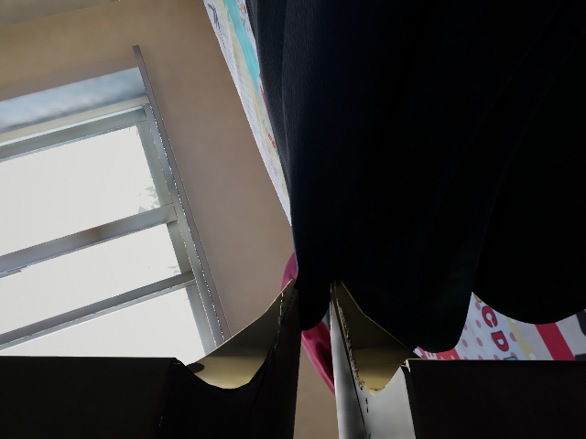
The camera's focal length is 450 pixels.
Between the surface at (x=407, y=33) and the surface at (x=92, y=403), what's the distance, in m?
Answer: 0.076 meters
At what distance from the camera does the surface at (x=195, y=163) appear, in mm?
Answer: 1532 millimeters
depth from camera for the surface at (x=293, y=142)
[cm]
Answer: 13.4 centimeters
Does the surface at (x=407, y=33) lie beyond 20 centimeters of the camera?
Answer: no
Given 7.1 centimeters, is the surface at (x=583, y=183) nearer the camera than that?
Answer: no
